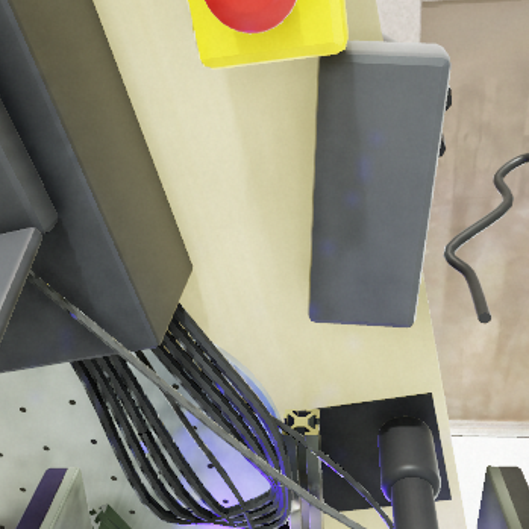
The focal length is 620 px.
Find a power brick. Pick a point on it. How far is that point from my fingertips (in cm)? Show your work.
Where the fingertips would meet: pixel (286, 449), depth ≈ 14.7 cm
Power brick: pixel (382, 252), depth ≈ 34.3 cm
Ahead = object depth - fingertip depth = 34.3 - 14.7 = 19.6 cm
Right of the fingertips ≈ 4.8 cm
Down from the fingertips ≈ -4.8 cm
Distance = √(ahead² + right² + down²) = √(19.6² + 4.8² + (-4.8)²) = 20.7 cm
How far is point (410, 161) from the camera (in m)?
0.316
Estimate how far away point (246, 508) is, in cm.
44.4
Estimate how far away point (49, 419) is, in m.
0.461
